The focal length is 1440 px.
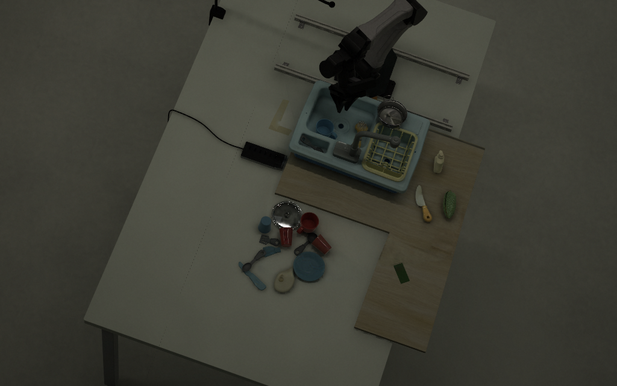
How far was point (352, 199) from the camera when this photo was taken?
4.60 m

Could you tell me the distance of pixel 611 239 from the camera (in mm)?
5483

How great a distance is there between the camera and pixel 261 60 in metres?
4.79

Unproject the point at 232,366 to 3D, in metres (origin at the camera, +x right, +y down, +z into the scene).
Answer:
(-0.227, 0.521, 4.333)

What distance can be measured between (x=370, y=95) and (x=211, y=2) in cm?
121.9

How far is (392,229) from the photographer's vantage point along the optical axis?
4570mm

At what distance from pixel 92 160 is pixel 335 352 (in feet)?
4.80

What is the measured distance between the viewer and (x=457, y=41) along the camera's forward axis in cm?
490.6

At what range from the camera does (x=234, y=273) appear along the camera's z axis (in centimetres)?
445.9

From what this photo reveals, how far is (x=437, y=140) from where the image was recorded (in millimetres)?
4723

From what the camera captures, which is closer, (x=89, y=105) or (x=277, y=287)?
(x=277, y=287)

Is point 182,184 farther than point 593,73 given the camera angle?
No

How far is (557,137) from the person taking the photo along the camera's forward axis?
564.5 cm

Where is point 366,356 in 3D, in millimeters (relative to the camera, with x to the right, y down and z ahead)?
(176, 499, 4394)

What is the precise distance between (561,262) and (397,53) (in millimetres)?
1136

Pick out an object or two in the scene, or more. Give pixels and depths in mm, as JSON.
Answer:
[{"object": "silver pot lid", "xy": [285, 213], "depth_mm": 4550}, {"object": "silver metal pot", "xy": [392, 118], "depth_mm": 4634}, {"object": "red cup", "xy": [310, 219], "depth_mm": 4561}, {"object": "grey faucet", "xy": [341, 148], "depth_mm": 4555}, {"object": "toy knife", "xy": [419, 195], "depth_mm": 4626}, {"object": "usb hub", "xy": [278, 158], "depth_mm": 4627}]

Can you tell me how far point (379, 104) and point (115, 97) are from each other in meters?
1.31
